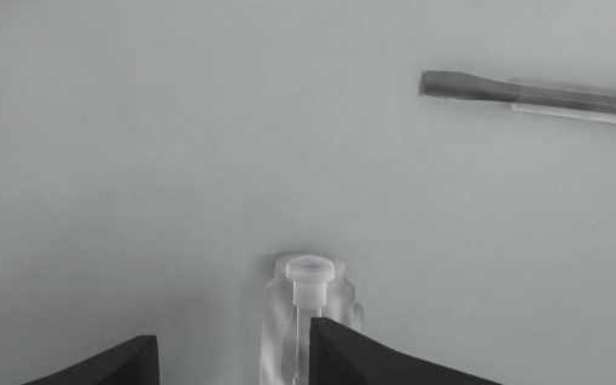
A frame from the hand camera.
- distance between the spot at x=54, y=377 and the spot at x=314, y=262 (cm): 6.6
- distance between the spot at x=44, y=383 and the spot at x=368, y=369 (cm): 3.4
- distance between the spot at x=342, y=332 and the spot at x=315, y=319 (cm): 1.4
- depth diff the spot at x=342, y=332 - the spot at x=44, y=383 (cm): 2.0
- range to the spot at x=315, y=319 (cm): 11.6
